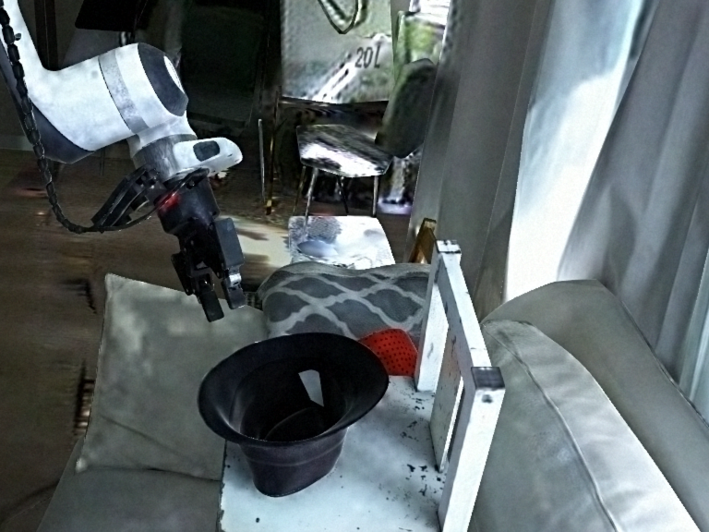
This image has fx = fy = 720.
Would you say the point at x=264, y=374 lies more than 40 centimeters from where the camera is?

Yes

Would you say the black hat located at x=284, y=423 lies more than 40 centimeters from where the camera is?

Yes

Would you say the point at x=123, y=438 lies more than 230 centimeters from where the camera is?

No

Would you say the point at x=439, y=357 lies more than 40 centimeters from where the camera is?

Yes

Would you say the point at x=291, y=396 lies more than 200 centimeters from where the camera is?

No

Would you say the point at x=451, y=331 lies more than 140 centimeters from where the camera is?

No

Guess how far the point at x=438, y=355 is from the lens. Measure in cm. Round it.

From the lens, the point at x=438, y=355 is about 99 centimeters away.

